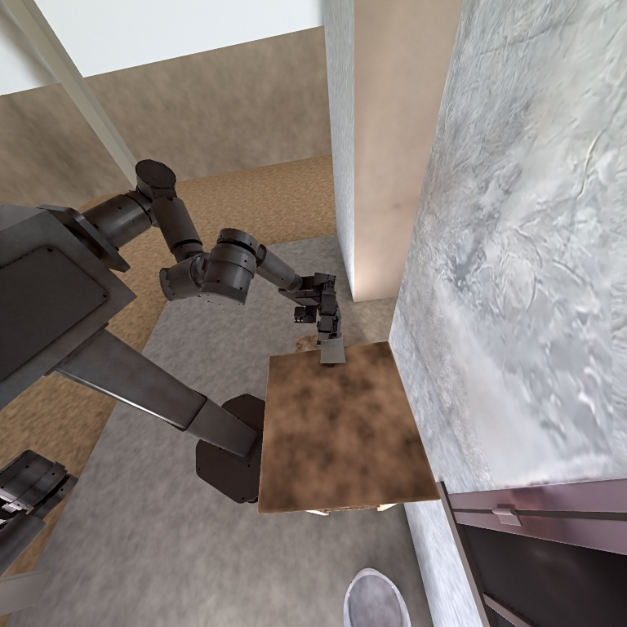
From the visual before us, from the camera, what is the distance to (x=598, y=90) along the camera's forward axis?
23.3 cm

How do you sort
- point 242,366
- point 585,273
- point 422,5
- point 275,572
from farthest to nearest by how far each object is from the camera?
point 242,366 → point 275,572 → point 422,5 → point 585,273

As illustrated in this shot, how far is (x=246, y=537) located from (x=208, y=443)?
63.5 cm

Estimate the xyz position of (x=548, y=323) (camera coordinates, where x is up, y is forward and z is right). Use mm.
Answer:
(-14, 318, 333)

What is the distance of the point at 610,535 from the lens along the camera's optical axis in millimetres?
274

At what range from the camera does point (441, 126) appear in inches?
19.89

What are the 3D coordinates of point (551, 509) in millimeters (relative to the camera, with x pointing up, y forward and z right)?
(-309, 353, 374)

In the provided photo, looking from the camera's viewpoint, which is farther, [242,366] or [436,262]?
[242,366]

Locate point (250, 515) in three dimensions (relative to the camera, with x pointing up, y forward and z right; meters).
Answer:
(-1.321, 1.467, -0.414)

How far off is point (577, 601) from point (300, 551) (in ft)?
4.830

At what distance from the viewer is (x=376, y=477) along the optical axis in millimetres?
356

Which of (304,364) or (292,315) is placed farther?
(292,315)

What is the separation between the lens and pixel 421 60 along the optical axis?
1157 mm

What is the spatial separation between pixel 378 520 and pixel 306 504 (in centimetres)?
146.8

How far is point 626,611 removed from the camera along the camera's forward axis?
27.7 centimetres

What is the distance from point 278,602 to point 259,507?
5.043 ft

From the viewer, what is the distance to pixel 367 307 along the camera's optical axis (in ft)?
8.048

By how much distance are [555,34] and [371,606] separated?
189.0 centimetres

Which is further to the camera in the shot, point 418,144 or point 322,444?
point 418,144

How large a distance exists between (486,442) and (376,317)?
189.2 cm

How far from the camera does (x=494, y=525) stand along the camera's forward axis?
1.649 feet

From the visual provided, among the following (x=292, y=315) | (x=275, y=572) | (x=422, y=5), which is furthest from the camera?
(x=292, y=315)

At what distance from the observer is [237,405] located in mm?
1530
